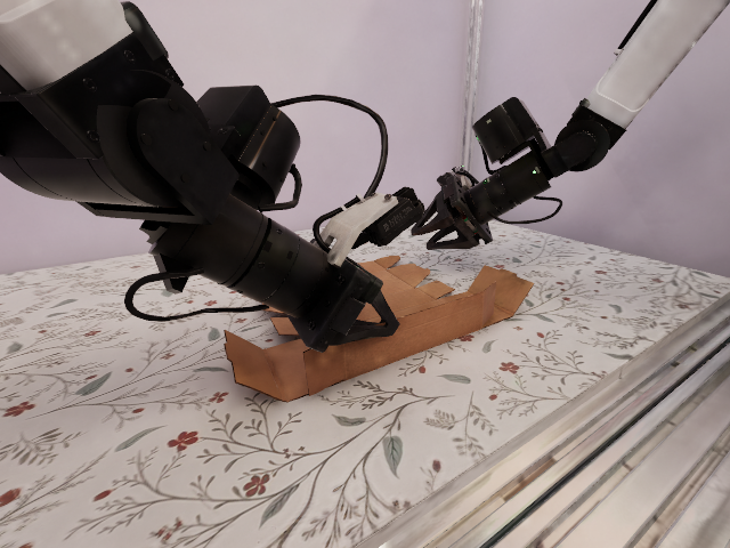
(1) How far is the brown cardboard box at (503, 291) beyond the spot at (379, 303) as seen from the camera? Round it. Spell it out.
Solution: six inches
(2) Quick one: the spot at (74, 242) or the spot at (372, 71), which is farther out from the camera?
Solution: the spot at (372, 71)
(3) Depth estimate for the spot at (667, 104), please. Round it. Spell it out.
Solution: twenty-two inches
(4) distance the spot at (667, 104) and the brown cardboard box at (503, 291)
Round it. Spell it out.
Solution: twenty inches
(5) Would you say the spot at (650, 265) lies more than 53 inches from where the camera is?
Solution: nope
